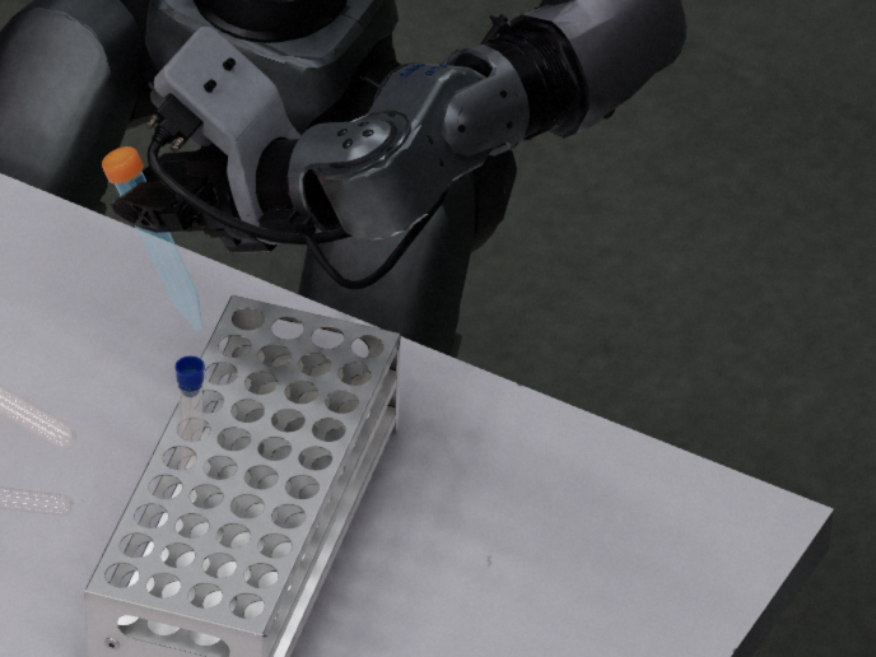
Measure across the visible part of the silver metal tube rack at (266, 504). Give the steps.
Physical span ≈ 12.1 cm
Opposite edges: (146, 464), (337, 550)
Apparent span = √((337 - 146)² + (550 - 464)²) = 209 px
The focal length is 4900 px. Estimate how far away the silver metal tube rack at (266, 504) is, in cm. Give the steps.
Distance from the camera = focal length × physical span / apparent span = 4900 × 12.1 / 209 = 283.7 cm
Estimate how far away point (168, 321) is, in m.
2.868
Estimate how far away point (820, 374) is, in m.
3.782
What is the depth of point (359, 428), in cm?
270.6
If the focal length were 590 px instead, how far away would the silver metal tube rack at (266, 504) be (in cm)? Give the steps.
Distance from the camera = focal length × physical span / apparent span = 590 × 12.1 / 209 = 34.2 cm
